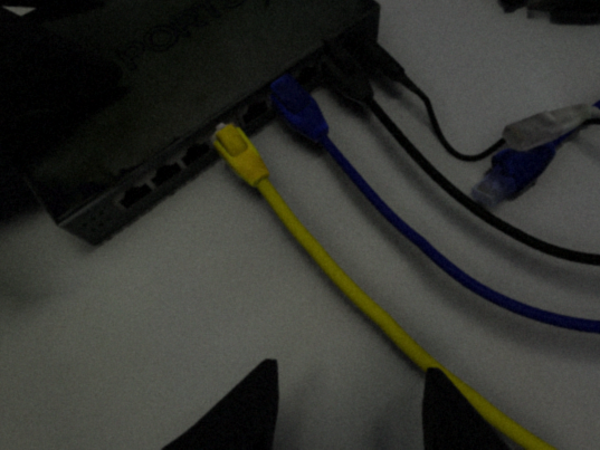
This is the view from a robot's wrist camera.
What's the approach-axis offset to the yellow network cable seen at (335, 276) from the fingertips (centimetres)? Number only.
5.8

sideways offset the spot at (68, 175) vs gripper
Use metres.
left: 0.106

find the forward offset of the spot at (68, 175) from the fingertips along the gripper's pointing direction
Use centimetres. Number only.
6.9

